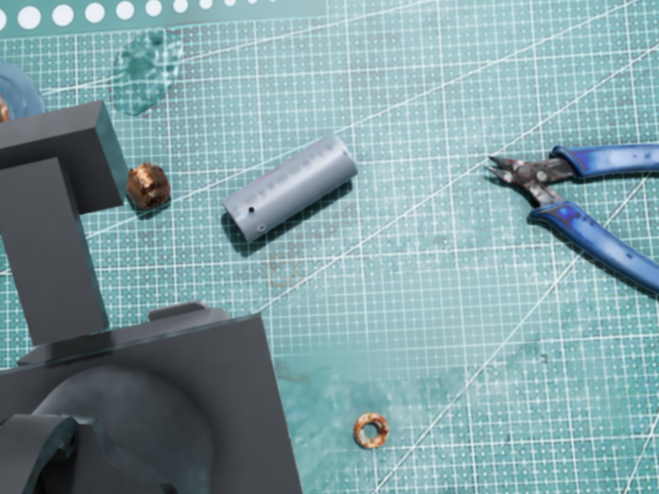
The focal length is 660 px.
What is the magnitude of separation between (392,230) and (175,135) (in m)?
0.13

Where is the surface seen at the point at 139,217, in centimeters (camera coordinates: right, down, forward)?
(-10.1, -1.6, 34.4)

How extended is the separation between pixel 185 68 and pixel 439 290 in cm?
18.0

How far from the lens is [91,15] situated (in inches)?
13.89

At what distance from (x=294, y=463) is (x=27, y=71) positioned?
0.887 feet

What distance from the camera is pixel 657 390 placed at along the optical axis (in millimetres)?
345

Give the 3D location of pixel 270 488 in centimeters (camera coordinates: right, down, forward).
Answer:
(-1.8, 7.4, 20.1)

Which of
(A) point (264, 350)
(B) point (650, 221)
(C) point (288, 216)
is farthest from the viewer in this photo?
(B) point (650, 221)

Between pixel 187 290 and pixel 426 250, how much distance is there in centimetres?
12.7

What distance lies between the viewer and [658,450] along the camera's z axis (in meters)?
0.34

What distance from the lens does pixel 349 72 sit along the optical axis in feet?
1.17

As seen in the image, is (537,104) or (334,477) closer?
(334,477)

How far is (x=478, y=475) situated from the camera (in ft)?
1.10

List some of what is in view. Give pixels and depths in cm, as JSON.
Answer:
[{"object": "grey tube", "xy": [314, 172], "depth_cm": 32.3}, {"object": "small copper wire coil", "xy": [382, 424], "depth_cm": 33.0}]

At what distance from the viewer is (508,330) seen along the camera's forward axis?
1.132 feet

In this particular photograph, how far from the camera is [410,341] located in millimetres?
342

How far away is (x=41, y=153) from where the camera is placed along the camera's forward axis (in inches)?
6.65
